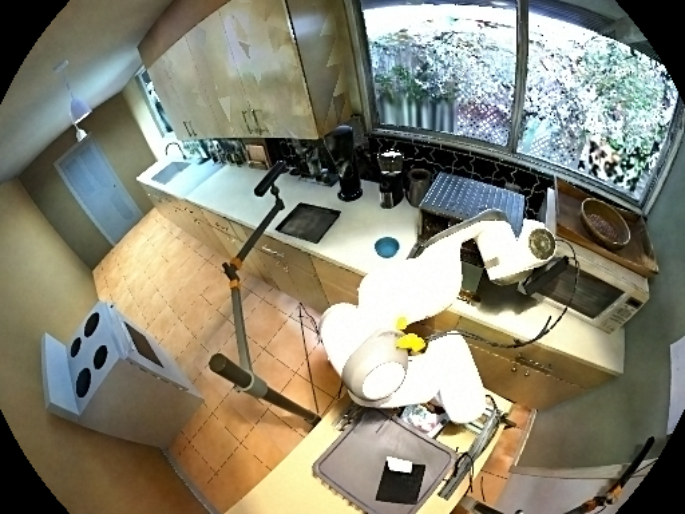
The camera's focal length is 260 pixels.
Work out which of the coffee maker at 345,145 and the brown round basket at 606,220 is closer to the camera. Use a full sentence.
Looking at the coffee maker at 345,145 and the brown round basket at 606,220, what sits nearer the lens is the brown round basket.
Could you estimate how far the wooden tray at 563,197 is from the camera? Use a full sentence.
The distance between the camera and the wooden tray at 563,197 comes out to 78.9 centimeters.
How far is the black baking tray at 303,218 from me, looking through this camera? Use a full sentence.
Along the camera's viewing axis, the black baking tray at 303,218 is 145.1 centimeters out.
If you stretched a string from the coffee maker at 345,145 straight to the brown round basket at 606,220, how long would it be? Use a full sentence.
The segment joining the coffee maker at 345,145 and the brown round basket at 606,220 has a length of 127.8 centimeters.
Not the pixel distance, the real one: how far is the point at 523,66 from the black baking tray at 303,218? Use a full sentence.
The distance from the point at 523,66 to the black baking tray at 303,218 is 137.0 centimeters.
Is the point at 523,66 more in the foreground than the point at 600,281?
No
